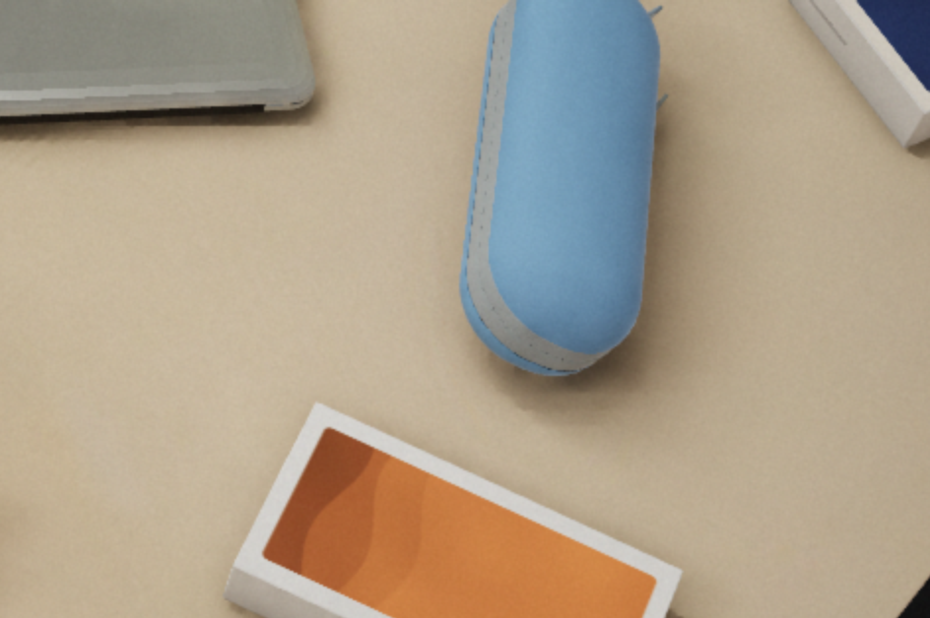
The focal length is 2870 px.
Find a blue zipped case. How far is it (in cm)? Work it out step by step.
Pixel: (572, 136)
Edge pixels: (473, 173), (650, 195)
Size in the image = √((650 - 473)² + (195 - 173)²) = 178 px
True size ≈ 7.8 cm
Distance = focal length × true size / size in the image = 2870 × 7.8 / 178 = 125.8 cm
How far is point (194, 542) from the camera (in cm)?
118.0
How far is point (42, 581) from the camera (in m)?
1.157
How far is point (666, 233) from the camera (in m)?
1.308
